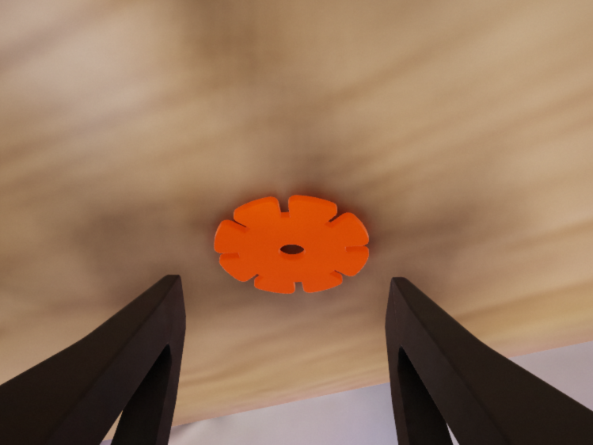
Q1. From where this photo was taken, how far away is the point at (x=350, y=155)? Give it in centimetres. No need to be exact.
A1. Around 10 centimetres.

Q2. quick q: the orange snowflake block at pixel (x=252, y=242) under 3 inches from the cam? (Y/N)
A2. N.

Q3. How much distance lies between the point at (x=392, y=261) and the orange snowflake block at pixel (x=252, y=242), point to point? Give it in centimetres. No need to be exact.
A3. Around 3 centimetres.

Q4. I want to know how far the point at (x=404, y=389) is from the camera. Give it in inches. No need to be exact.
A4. Around 4 inches.

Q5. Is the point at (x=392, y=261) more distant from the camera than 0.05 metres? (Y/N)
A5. Y.

